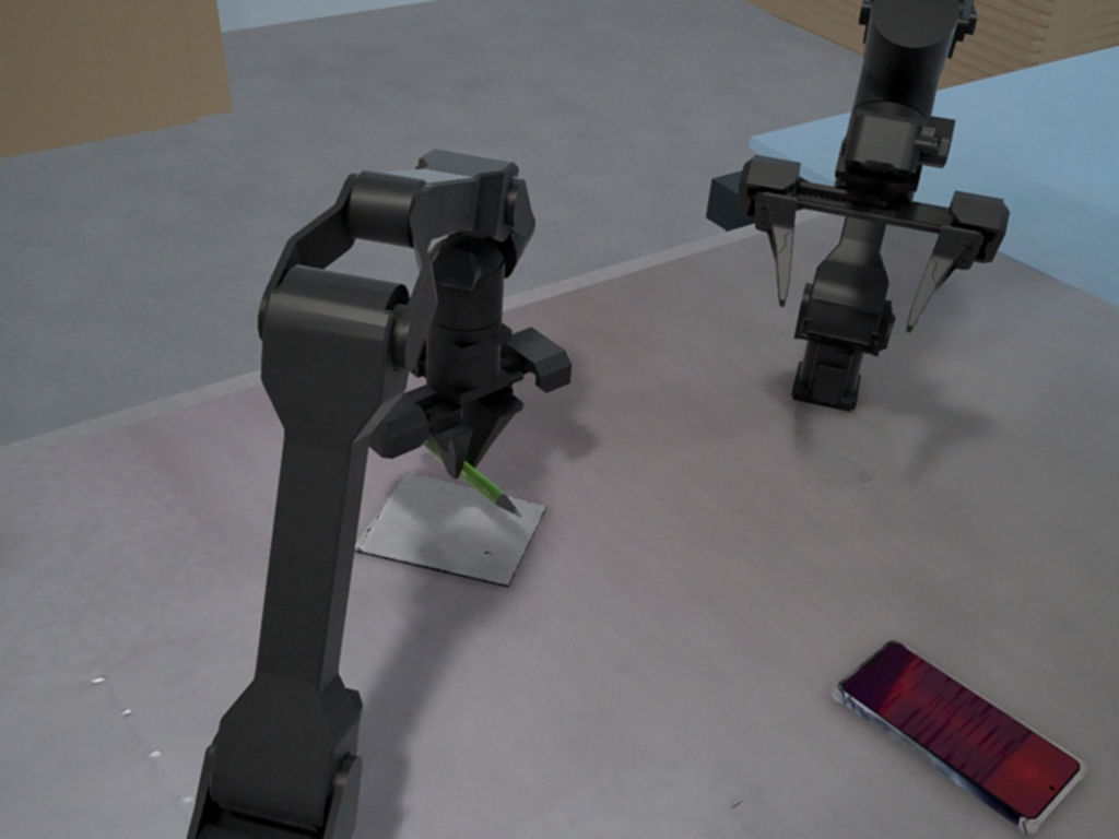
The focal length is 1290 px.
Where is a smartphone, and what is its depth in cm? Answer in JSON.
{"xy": [896, 686], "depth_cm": 98.0}
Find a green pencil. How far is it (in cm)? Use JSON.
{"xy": [485, 488], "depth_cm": 104.0}
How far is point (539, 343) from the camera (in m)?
1.054
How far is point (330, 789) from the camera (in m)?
0.730
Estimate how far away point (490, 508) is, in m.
1.125
